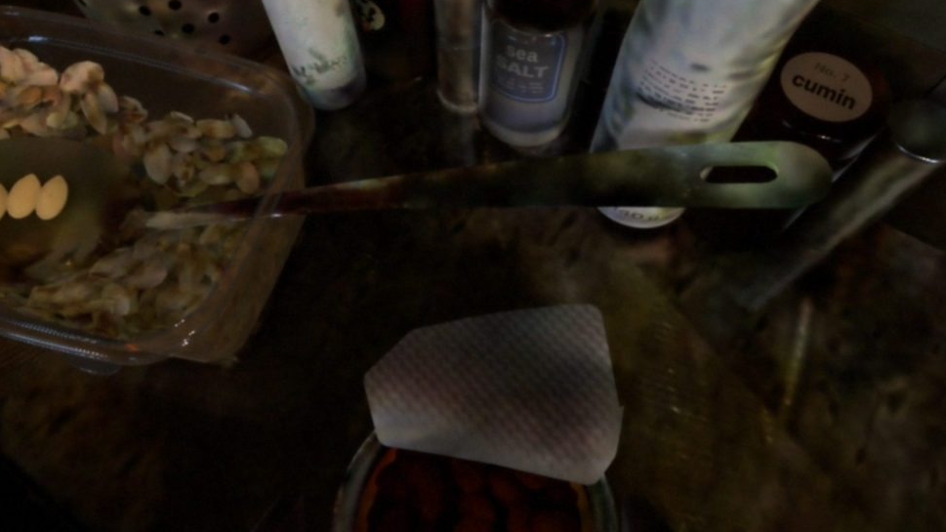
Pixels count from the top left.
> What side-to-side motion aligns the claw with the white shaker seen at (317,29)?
Left: 0.066 meters
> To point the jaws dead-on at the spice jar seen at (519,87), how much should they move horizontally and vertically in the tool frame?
Right: 0.024 meters; up: 0.148 meters
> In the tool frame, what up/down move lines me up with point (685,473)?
Down: 0.013 meters
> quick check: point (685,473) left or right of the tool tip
Right
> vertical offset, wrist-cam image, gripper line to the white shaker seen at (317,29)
Up: 0.175 meters
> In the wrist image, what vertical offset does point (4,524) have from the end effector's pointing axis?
Down: 0.028 meters
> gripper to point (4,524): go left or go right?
Left
